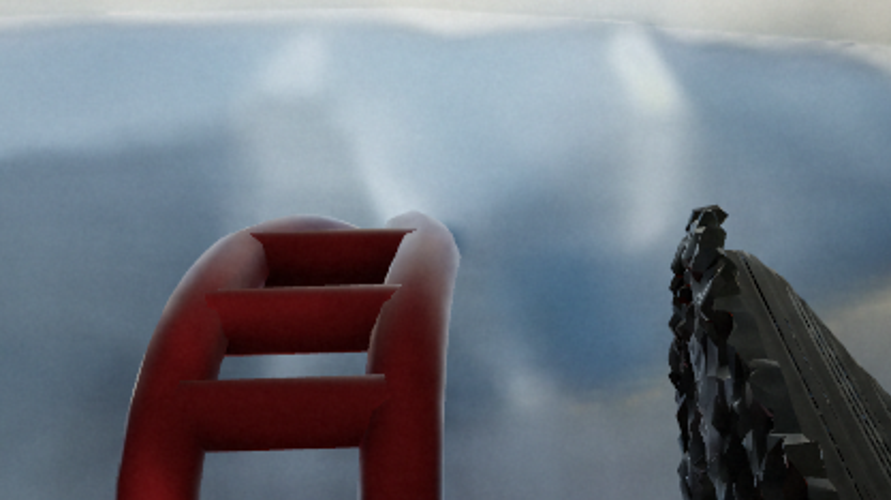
In the direction the fingers point, how far is the point at (624, 428) ahead of the jaws? Use centimetres. 4.0 centimetres
does the gripper's pointing line pass within 4 centimetres of the point at (624, 428) No
How far is it, along the gripper's heading, from the fingertips to the point at (101, 372)? Use centimetres. 4.3 centimetres
can u tell if the point at (101, 372) is left or right of gripper Left
